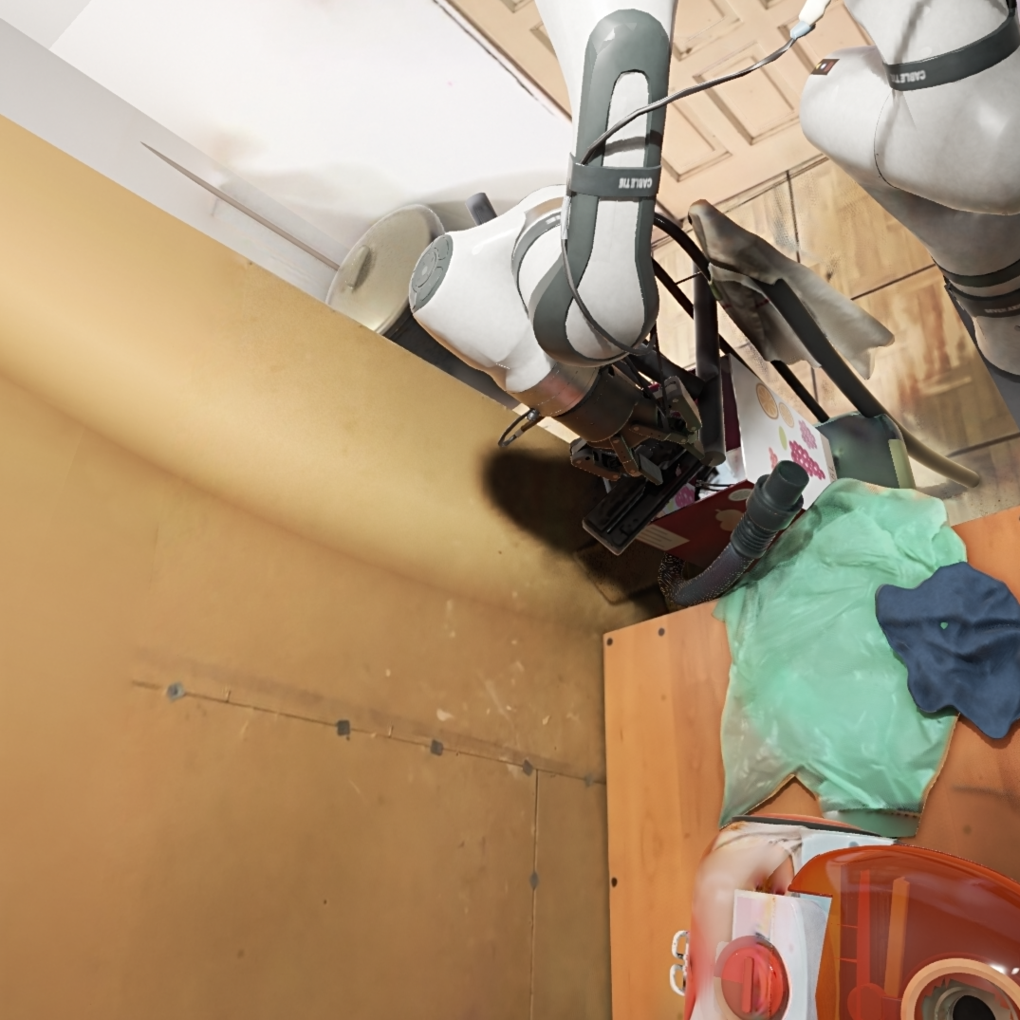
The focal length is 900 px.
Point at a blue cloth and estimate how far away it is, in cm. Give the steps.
Location: (996, 673)
Endpoints: (918, 708), (1006, 585)
Size in pixels = sqrt((1006 - 918)^2 + (708 - 585)^2) = 151 px
Physical size: about 15.1 cm
Distance from the camera = focal length * physical size / size in pixels = 900 * 15.1 / 151 = 90.0 cm
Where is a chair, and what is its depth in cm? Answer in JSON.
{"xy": [871, 442], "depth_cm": 131.3}
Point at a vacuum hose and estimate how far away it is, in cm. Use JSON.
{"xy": [760, 525], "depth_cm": 98.9}
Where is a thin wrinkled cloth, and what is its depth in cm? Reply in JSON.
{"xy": [736, 287], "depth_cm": 116.8}
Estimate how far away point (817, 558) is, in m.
1.05
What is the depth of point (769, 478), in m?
0.98
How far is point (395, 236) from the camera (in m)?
2.39
